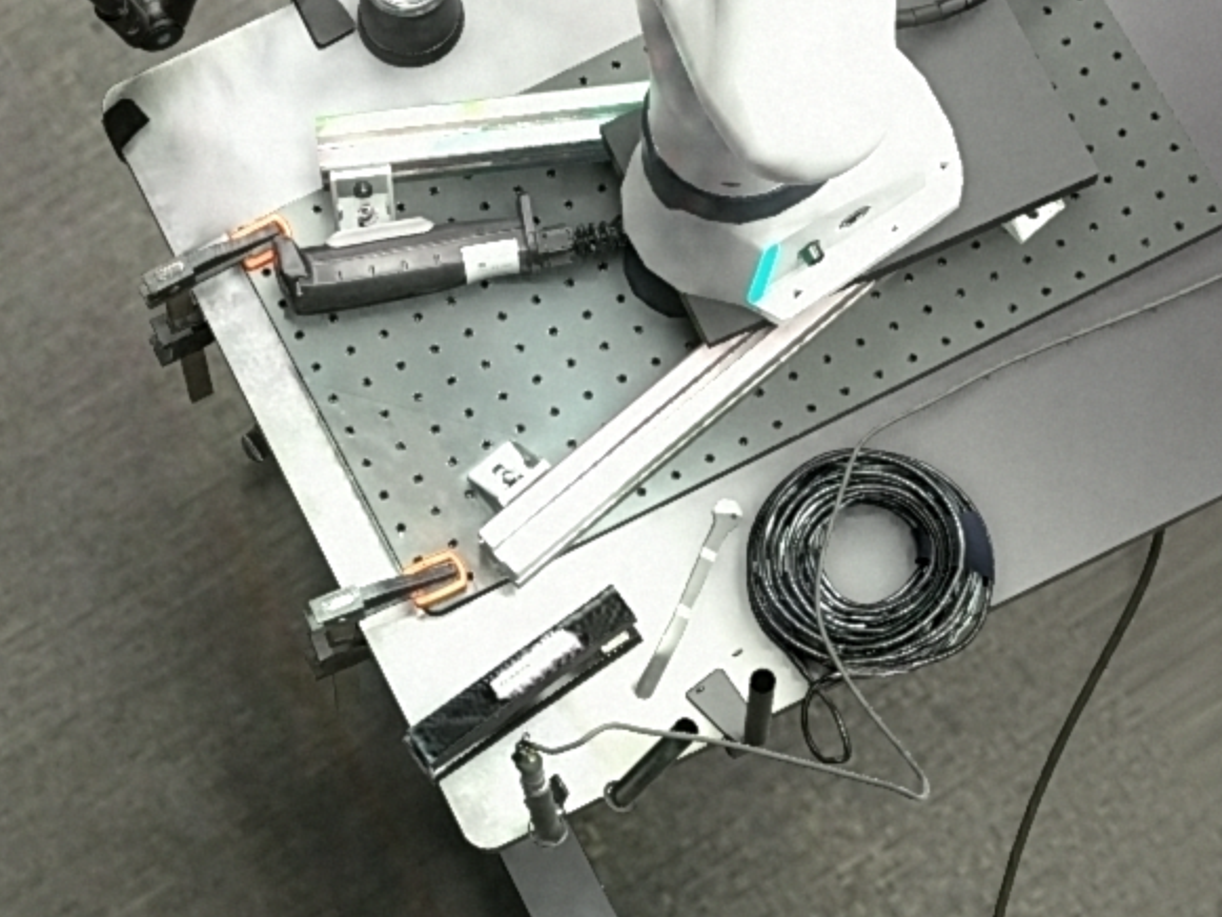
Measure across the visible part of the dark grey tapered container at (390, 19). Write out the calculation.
Real size ~ 7.3 cm
Opposite edges: (360, 0), (462, 0)
Apparent size = 462 - 360 = 102 px
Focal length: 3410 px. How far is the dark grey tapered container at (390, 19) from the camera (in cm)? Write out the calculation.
Distance = focal length * real size / apparent size = 3410 * 7.3 / 102 = 244.0 cm
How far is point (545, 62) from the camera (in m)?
2.35
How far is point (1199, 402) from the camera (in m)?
2.27
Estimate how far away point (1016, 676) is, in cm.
302.8
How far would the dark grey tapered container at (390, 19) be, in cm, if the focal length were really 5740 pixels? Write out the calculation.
Distance = focal length * real size / apparent size = 5740 * 7.3 / 102 = 410.8 cm
